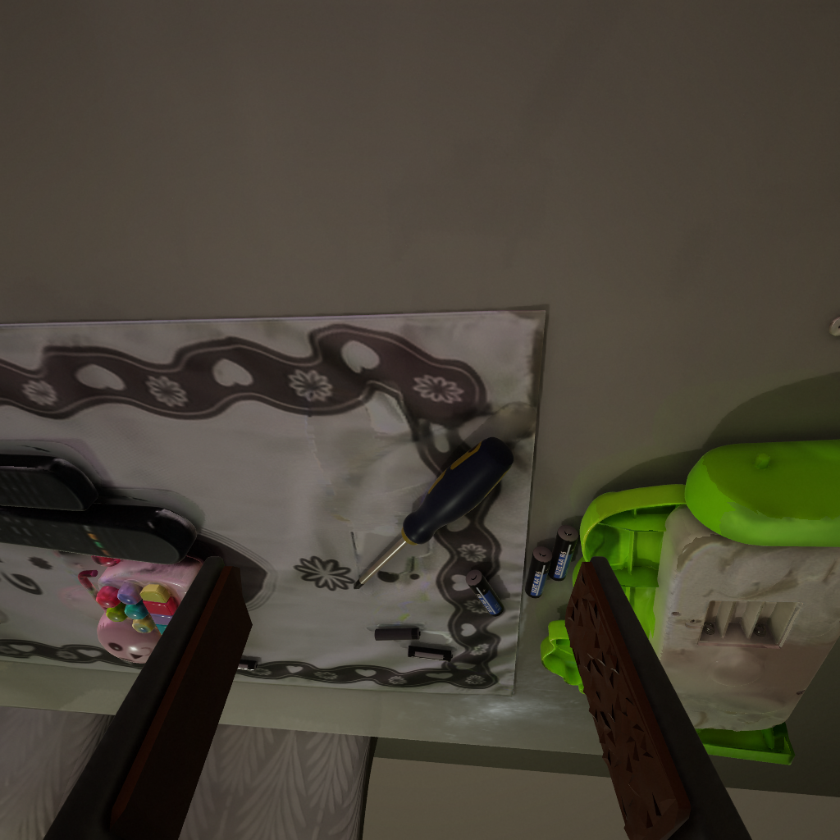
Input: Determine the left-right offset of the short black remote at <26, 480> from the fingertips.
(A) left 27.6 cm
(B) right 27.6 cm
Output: (A)
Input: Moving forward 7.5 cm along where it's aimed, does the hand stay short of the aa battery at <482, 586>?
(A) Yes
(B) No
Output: (A)
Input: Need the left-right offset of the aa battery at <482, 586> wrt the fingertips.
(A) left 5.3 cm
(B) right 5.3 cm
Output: (B)
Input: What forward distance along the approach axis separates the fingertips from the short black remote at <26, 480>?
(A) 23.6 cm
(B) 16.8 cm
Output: (B)
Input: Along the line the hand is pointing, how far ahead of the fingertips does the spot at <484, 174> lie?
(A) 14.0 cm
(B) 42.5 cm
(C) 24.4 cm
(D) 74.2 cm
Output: (A)
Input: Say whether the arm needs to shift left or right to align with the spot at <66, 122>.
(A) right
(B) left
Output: (B)
